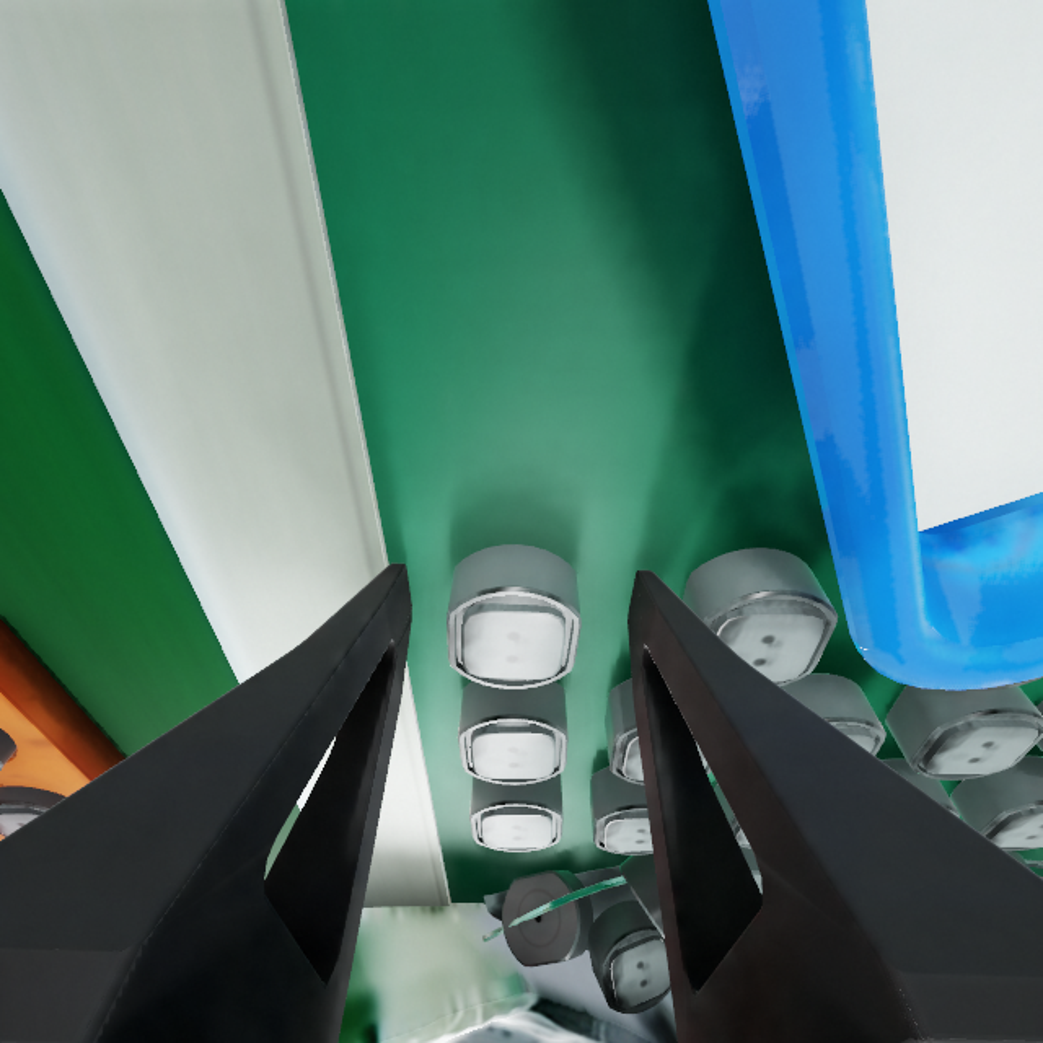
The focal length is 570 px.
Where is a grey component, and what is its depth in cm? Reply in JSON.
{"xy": [514, 589], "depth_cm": 9.6}
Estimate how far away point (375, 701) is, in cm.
9.9
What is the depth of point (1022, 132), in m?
0.065
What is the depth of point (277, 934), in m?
0.060
